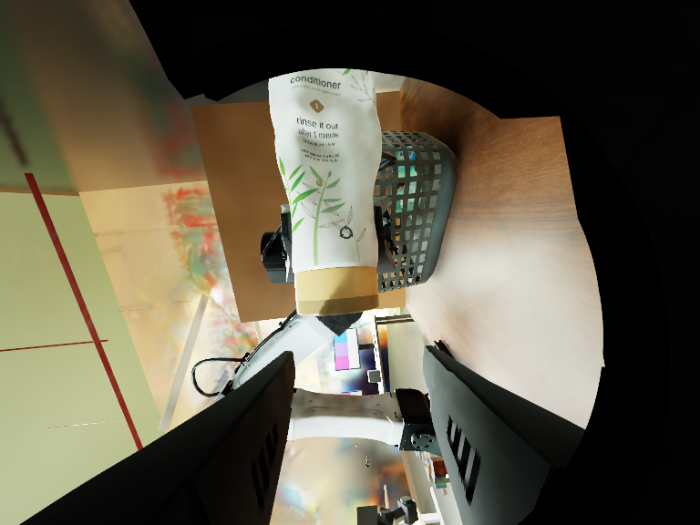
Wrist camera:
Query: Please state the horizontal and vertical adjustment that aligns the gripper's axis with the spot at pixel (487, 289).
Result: Right 232 mm and down 87 mm
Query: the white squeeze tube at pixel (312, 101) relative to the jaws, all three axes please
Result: Left 25 mm, up 122 mm and forward 73 mm
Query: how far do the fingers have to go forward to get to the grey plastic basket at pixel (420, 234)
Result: About 389 mm
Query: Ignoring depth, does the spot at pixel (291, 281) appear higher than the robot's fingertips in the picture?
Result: Yes
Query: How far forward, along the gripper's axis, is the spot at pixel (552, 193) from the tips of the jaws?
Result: About 169 mm
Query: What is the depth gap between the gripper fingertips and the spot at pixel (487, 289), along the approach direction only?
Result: About 255 mm
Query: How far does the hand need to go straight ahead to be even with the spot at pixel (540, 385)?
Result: About 133 mm
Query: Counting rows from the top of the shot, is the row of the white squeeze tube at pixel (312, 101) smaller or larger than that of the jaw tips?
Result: Smaller
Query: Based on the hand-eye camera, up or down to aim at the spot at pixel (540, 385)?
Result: Down
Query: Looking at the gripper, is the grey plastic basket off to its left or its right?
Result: Right
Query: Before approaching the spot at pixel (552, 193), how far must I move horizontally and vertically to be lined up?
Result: Right 220 mm and up 69 mm
